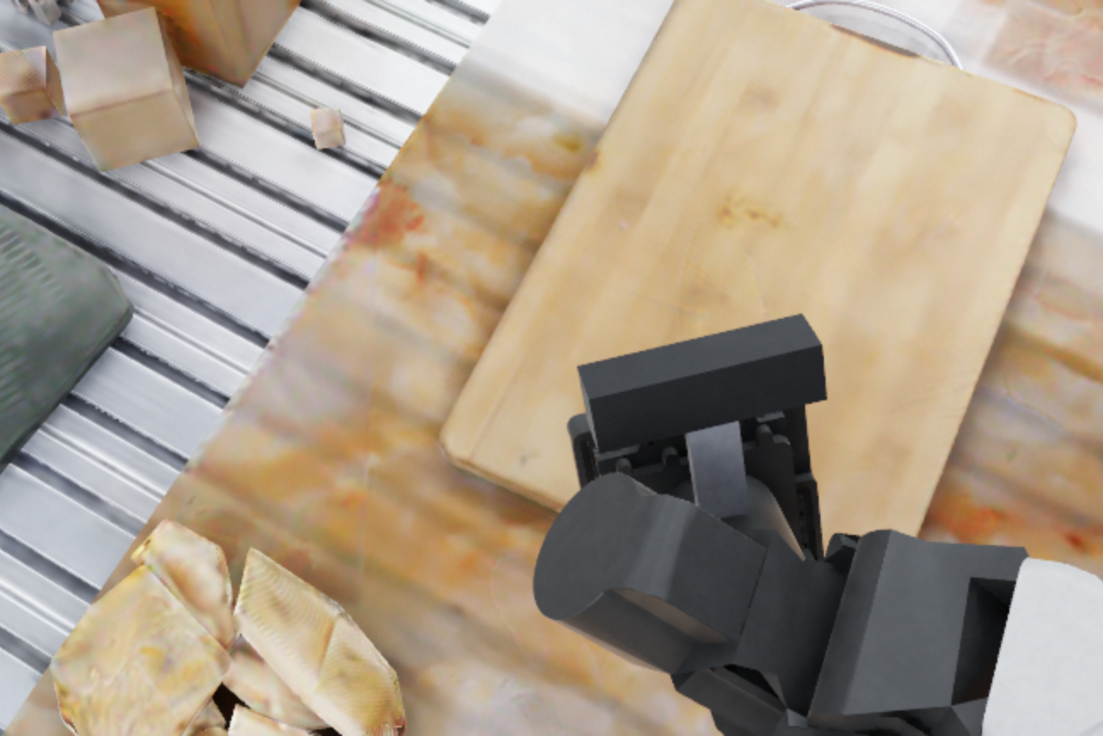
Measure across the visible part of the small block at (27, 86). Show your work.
Real size ≈ 4.1 cm
Endpoints: (22, 49), (33, 120)
Apparent size = √((33 − 22)² + (120 − 49)²) = 72 px
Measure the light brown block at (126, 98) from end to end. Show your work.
Real size ≈ 8.1 cm
Endpoints: (106, 19), (142, 161)
Apparent size = √((142 − 106)² + (161 − 19)²) = 146 px
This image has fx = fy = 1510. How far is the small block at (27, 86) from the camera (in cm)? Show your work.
Distance = focal length × real size ÷ apparent size = 1510 × 4.1 ÷ 72 = 86.0 cm
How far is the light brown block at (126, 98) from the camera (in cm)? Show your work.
Distance = focal length × real size ÷ apparent size = 1510 × 8.1 ÷ 146 = 83.8 cm
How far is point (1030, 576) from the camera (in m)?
0.476
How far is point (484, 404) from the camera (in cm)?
78.1
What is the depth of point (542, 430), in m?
0.774
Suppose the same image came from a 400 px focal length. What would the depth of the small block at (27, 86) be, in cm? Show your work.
Distance = focal length × real size ÷ apparent size = 400 × 4.1 ÷ 72 = 22.8 cm
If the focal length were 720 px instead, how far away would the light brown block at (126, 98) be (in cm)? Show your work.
Distance = focal length × real size ÷ apparent size = 720 × 8.1 ÷ 146 = 39.9 cm
